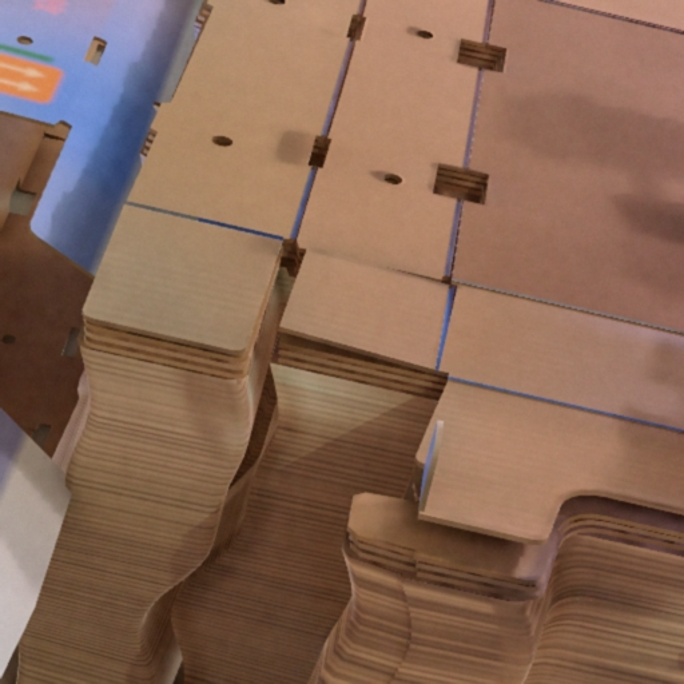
Find the real distance, not the image one, between the surface at x=23, y=210 and the surface at x=285, y=223. [centimeters] Reply in plain English.

From the surface at x=23, y=210 to the surface at x=285, y=223 it is 56.1 cm.

Along the viewing direction, how far away is the surface at x=206, y=183? [centimeters] Reply in plain English.

Seen from the camera, the surface at x=206, y=183 lies at a depth of 108.5 cm.

Which sits closer to the camera, the surface at x=285, y=223 or the surface at x=410, y=84, in this frame? Reply in plain English.

Looking at the surface at x=285, y=223 and the surface at x=410, y=84, what sits nearer the lens is the surface at x=285, y=223.

Depth check: which is nearer the camera, the surface at x=23, y=210 or the surface at x=477, y=317? Reply in plain English.

When the surface at x=23, y=210 and the surface at x=477, y=317 are compared by distance to the camera, the closer is the surface at x=477, y=317.

How much distance lies between the surface at x=477, y=317 and the surface at x=327, y=155, point to point? [centimeters] Reply in plain English.

The 3D distance between the surface at x=477, y=317 and the surface at x=327, y=155 comes to 16.7 cm.

